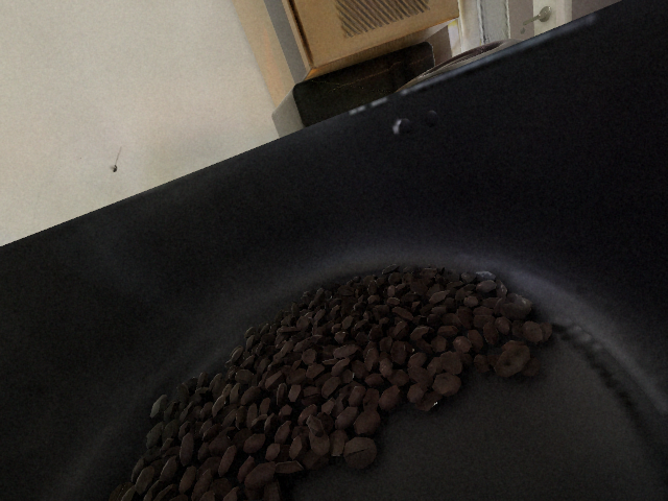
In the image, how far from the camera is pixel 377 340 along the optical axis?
0.419 feet

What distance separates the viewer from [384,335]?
0.14 meters

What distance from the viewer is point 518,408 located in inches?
3.62

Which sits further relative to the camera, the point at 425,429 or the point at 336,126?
the point at 336,126

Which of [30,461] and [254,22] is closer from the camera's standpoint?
[30,461]

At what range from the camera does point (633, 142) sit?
0.258 feet

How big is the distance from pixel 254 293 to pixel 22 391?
0.12 m

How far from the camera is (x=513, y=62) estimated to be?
0.10 metres

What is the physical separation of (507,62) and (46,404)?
0.790ft

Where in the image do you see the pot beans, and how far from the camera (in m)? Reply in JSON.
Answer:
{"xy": [483, 320], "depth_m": 0.121}

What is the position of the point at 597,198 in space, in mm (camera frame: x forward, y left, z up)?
(95, -90, 18)

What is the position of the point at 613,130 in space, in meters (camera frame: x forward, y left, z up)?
(0.083, -0.083, 0.036)

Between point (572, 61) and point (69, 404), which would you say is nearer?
point (572, 61)

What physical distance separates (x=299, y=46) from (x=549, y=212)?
580 mm

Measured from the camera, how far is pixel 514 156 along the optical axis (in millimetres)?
120

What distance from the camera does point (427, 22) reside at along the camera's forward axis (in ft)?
1.82

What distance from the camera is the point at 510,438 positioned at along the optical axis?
0.281 ft

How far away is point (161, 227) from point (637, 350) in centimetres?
22.8
